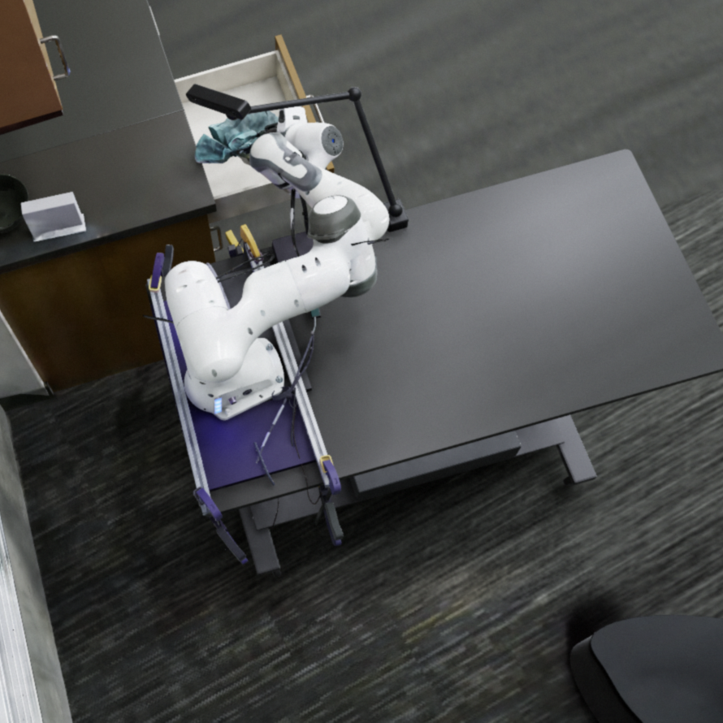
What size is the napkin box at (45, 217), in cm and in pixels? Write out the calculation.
True span ≈ 13.6 cm
Endpoints: (26, 222), (80, 211)
Span in pixels = sqrt((80 - 26)^2 + (222 - 211)^2) = 55 px
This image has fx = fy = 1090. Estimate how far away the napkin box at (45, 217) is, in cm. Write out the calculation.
Depth = focal length * true span / span in pixels = 1090 * 13.6 / 55 = 269.5 cm
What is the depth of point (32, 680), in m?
2.319
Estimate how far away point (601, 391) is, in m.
2.385
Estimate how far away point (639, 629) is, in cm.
262.3
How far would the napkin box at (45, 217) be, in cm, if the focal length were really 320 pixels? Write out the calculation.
Depth = focal length * true span / span in pixels = 320 * 13.6 / 55 = 79.1 cm
